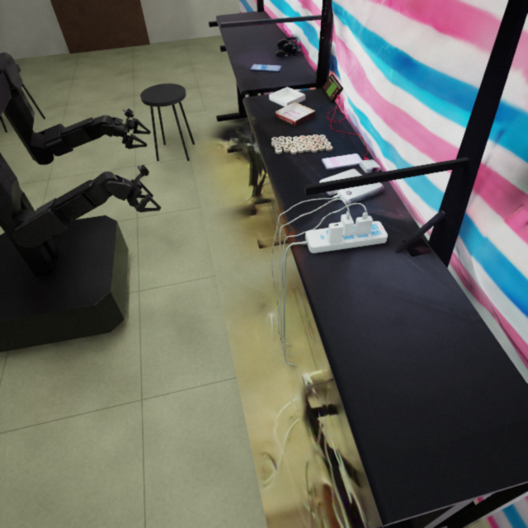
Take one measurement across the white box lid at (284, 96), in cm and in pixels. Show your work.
Actual size ~ 14.2 cm
Opposite edges: (271, 101), (300, 92)
Apparent size = sqrt((300 - 271)**2 + (101 - 92)**2) = 30 px
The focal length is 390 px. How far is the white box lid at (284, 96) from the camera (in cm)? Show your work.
Depth = focal length * actual size / apparent size = 390 * 14.2 / 30 = 184.6 cm
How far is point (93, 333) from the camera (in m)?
1.787
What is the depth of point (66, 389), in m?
1.669
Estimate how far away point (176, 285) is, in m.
2.044
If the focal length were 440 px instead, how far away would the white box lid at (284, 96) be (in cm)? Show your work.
Depth = focal length * actual size / apparent size = 440 * 14.2 / 30 = 208.3 cm
